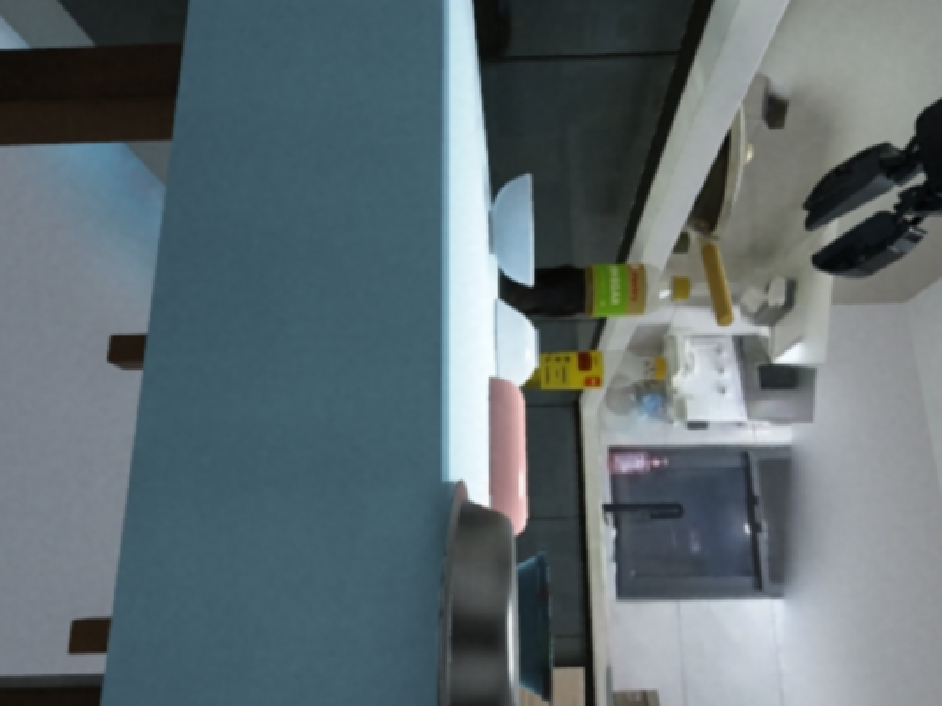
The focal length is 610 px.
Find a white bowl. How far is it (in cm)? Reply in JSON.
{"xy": [516, 198], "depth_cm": 52.6}
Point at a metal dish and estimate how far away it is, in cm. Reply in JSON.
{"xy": [472, 599], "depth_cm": 17.4}
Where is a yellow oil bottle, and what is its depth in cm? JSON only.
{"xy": [617, 367], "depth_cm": 73.6}
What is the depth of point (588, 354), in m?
0.744
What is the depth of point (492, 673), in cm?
16.8
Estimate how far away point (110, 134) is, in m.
0.345
